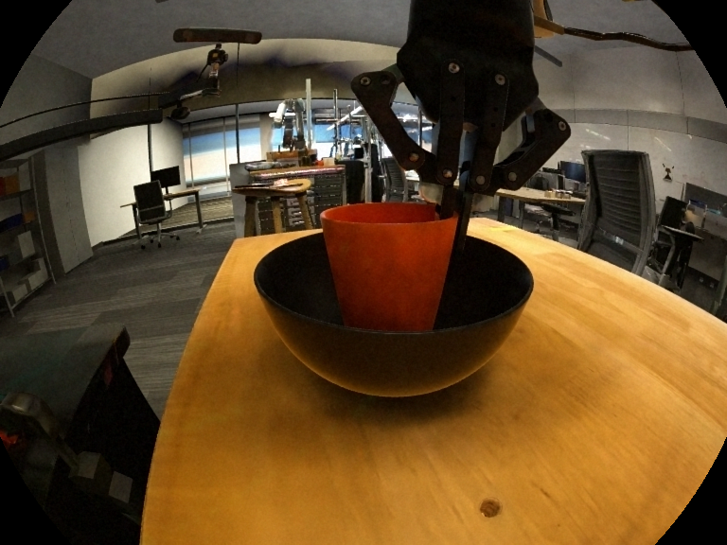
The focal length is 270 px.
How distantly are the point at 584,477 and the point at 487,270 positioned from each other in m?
0.16

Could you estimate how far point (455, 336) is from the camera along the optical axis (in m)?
0.10

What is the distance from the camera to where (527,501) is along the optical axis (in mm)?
74

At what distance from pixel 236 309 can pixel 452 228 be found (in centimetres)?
20.6

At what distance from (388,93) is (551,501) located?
8.25 inches

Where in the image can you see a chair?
(613, 204)

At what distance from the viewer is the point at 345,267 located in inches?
5.38

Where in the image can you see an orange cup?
(398, 283)

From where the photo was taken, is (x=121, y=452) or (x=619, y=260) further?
(x=619, y=260)

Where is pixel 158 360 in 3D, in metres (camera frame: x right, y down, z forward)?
(-1.100, 0.475, 1.137)

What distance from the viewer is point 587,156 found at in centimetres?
102.0

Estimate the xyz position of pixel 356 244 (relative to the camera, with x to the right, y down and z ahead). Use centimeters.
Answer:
(-0.3, -1.3, 12.6)

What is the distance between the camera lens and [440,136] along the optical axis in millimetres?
123

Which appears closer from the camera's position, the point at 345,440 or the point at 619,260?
the point at 345,440

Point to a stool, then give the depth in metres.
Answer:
[299, 190], 1.031 metres

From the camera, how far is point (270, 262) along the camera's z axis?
0.585 feet

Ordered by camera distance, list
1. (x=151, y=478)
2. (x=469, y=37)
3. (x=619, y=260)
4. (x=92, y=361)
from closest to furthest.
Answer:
(x=151, y=478)
(x=469, y=37)
(x=92, y=361)
(x=619, y=260)

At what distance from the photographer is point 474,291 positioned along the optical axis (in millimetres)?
206

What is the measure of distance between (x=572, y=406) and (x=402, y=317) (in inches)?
4.81

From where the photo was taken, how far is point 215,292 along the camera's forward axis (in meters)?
0.28
